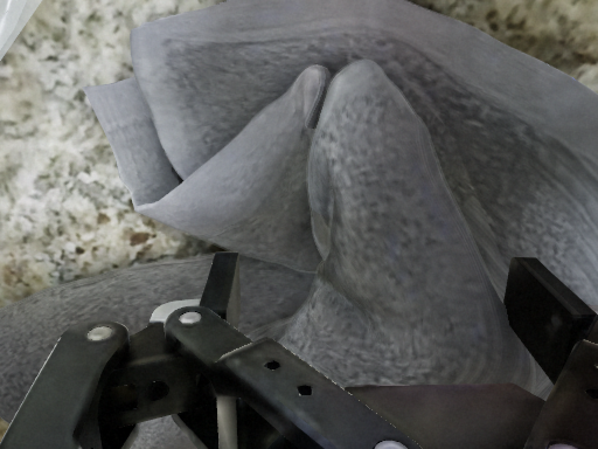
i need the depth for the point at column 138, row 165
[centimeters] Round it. About 21 cm
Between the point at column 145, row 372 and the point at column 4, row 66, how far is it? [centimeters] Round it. About 16 cm
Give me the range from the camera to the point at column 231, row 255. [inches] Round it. About 6 in
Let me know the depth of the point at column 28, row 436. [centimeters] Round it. About 8 cm
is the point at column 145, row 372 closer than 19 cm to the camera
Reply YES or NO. YES
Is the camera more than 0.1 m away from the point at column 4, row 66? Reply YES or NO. YES
